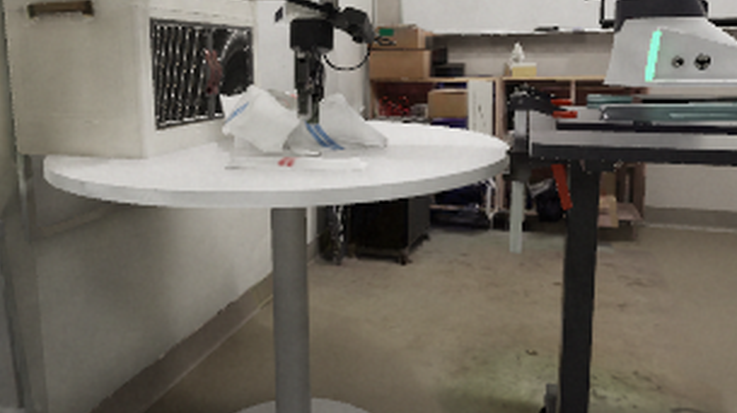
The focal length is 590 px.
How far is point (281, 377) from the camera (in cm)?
128.9
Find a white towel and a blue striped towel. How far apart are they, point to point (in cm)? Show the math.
White towel: at (322, 165), depth ≈ 93.8 cm
Blue striped towel: at (344, 126), depth ≈ 111.9 cm
Gap across the image ≈ 7.3 cm
Depth gap = 111.9 − 93.8 = 18.1 cm
Distance = √(gap across the image² + depth gap²) = √(7.3² + 18.1²) = 19.5 cm
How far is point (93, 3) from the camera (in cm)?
103.6
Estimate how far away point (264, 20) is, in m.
2.13
